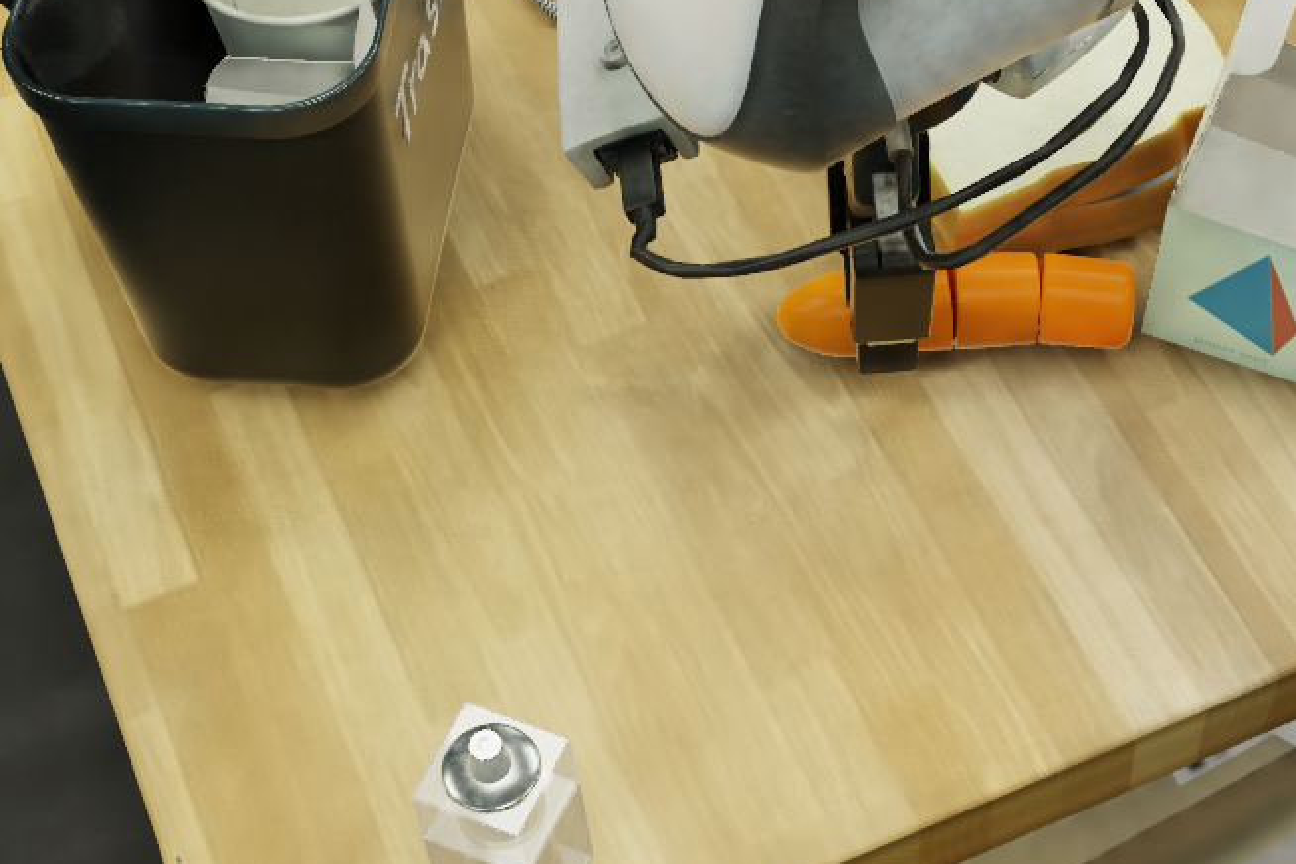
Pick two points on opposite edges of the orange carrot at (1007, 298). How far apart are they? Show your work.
Real size ≈ 3.2 cm
Endpoints: (951, 302), (1039, 296)
Size in pixels = √((1039 - 951)² + (302 - 296)²) = 88 px
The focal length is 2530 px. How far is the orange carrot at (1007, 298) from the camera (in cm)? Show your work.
Depth = focal length · real size / size in pixels = 2530 · 3.2 / 88 = 92.0 cm
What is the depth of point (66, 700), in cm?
170.2
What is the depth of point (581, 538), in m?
0.905
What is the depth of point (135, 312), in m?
0.924
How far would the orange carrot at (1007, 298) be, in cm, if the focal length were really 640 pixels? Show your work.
Depth = focal length · real size / size in pixels = 640 · 3.2 / 88 = 23.3 cm
